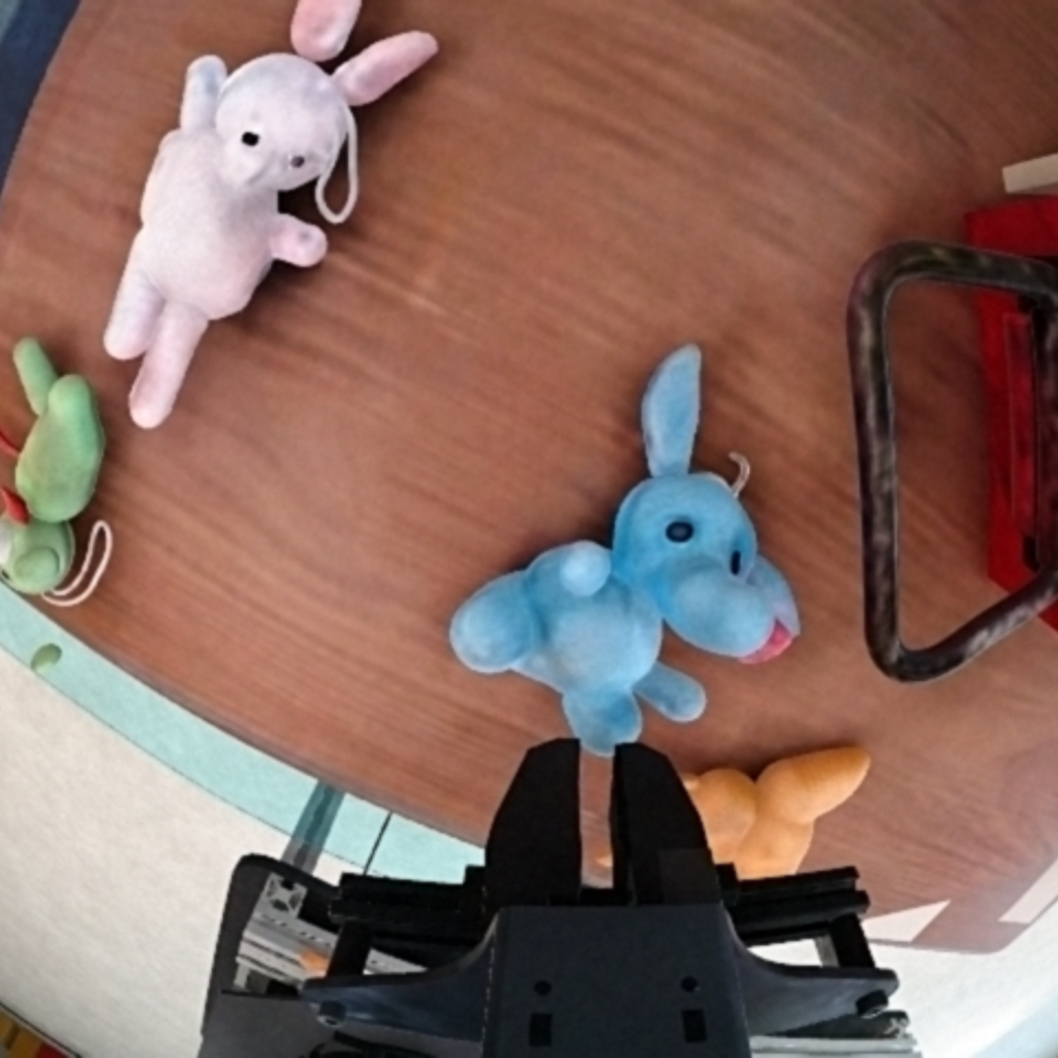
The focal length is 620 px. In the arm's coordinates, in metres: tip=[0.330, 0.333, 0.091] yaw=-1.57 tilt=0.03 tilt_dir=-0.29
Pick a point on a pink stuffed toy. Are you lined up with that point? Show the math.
Pink stuffed toy: at (241, 175)
Spot straight below the gripper: (593, 744)
Error right in the picture ~ -0.077 m
Error up in the picture ~ 0.137 m
Picture right, in the arm's axes = (cos(yaw), sin(yaw)) = (cos(-1.57), sin(-1.57)) = (0.001, -1.000)
Picture up, in the arm's axes = (-sin(yaw), cos(yaw)) = (1.000, 0.001)
Move = error right * picture right + error up * picture up = -0.077 * (0.001, -1.000) + 0.137 * (1.000, 0.001) = (0.137, 0.077) m
Target = tip + move = (0.330, 0.333) + (0.137, 0.077) = (0.467, 0.410) m
Distance to move = sqrt(0.137**2 + 0.077**2) = 0.157 m
Lined up (within 0.02 m)? 0.157 >= 0.02, so no
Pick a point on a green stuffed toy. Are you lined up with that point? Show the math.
Green stuffed toy: at (73, 430)
Spot straight below the gripper: (593, 744)
Error right in the picture ~ -0.142 m
Error up in the picture ~ 0.082 m
Picture right, in the arm's axes = (cos(yaw), sin(yaw)) = (cos(-1.57), sin(-1.57)) = (0.001, -1.000)
Picture up, in the arm's axes = (-sin(yaw), cos(yaw)) = (1.000, 0.001)
Move = error right * picture right + error up * picture up = -0.142 * (0.001, -1.000) + 0.082 * (1.000, 0.001) = (0.082, 0.142) m
Target = tip + move = (0.330, 0.333) + (0.082, 0.142) = (0.412, 0.475) m
Distance to move = sqrt(0.082**2 + 0.142**2) = 0.164 m
Lined up (within 0.02 m)? 0.164 >= 0.02, so no
